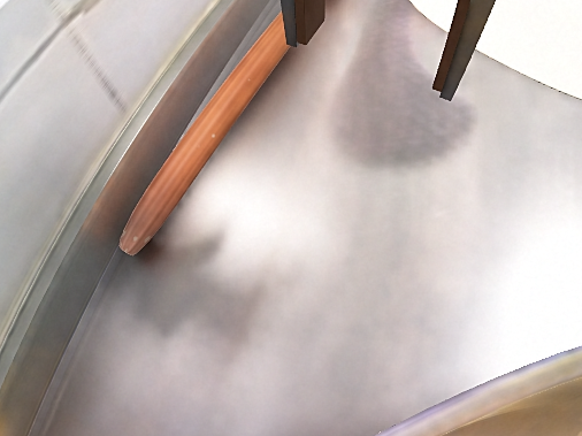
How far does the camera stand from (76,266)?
0.223 m

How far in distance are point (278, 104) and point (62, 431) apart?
266 millimetres

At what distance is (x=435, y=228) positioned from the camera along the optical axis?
0.218m

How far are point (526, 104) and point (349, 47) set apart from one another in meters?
0.143

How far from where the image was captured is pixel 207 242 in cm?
24.5

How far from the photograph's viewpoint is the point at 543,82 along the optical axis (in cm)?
24.2

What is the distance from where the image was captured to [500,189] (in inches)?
8.61

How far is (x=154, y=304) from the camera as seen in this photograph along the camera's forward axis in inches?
9.15

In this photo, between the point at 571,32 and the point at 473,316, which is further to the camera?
the point at 571,32

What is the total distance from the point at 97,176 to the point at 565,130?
1.001ft

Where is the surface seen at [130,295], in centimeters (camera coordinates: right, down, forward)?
(-9.8, 5.0, 23.8)

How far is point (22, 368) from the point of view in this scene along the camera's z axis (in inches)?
7.66

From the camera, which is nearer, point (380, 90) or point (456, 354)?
point (456, 354)

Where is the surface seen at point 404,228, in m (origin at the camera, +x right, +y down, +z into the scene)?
(0.063, 0.007, 0.223)

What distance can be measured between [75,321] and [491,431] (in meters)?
0.236

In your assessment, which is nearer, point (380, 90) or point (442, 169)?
point (442, 169)

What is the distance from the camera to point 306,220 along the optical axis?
0.781ft

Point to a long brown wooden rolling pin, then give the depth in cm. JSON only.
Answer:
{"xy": [177, 161], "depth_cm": 24.9}
